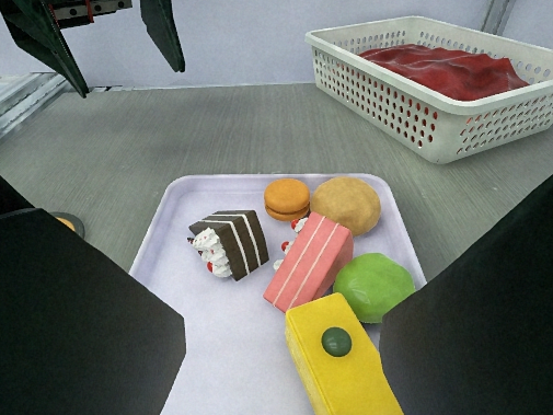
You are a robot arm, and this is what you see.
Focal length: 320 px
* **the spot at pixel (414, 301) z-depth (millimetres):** 68
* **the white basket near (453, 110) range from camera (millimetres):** 286
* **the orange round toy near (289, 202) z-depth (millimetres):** 267
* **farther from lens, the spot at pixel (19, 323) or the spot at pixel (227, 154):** spot at pixel (227, 154)
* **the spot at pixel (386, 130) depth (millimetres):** 395
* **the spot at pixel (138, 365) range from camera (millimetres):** 64
